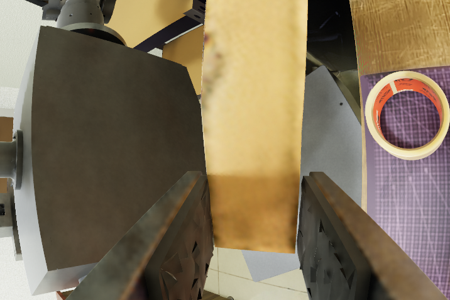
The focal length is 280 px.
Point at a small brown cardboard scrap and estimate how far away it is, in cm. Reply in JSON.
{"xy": [264, 43], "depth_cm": 5.9}
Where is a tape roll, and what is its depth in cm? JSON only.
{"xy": [389, 87], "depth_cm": 26.9}
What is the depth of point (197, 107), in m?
0.395
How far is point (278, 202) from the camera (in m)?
0.072
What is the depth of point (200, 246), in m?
0.058
